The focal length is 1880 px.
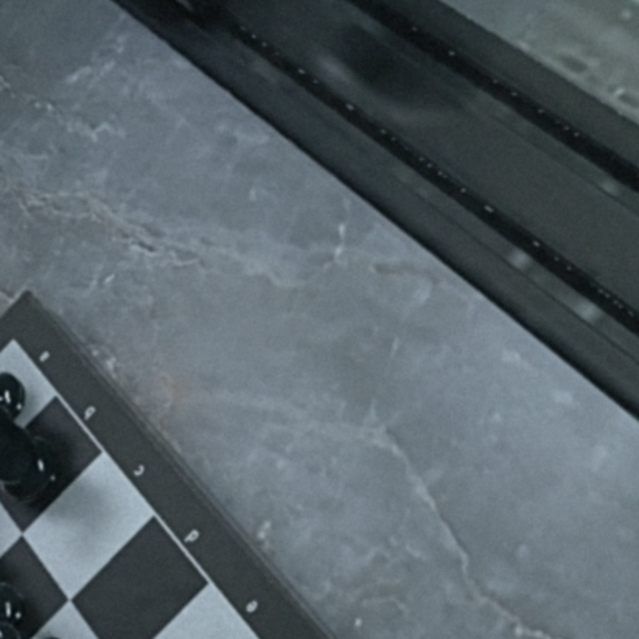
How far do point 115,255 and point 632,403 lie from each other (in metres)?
0.198

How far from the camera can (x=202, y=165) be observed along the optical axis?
1.912 ft

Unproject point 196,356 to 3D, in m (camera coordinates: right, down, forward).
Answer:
(-0.035, 0.011, 0.539)

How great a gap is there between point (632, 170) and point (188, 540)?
0.487 feet

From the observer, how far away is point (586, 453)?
448mm

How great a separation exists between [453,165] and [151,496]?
0.405 feet

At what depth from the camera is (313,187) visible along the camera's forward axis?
0.550 metres

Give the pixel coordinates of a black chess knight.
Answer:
(3,448)

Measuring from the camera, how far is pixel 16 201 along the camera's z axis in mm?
625

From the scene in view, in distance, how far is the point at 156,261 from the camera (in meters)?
0.571

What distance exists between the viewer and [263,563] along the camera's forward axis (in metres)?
0.460

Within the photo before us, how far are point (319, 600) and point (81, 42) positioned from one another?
26.1cm

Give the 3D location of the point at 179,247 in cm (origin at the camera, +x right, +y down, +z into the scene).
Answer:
(-4.2, -2.1, 56.8)

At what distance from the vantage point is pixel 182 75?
0.612 meters

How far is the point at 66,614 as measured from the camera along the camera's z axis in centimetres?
48.6
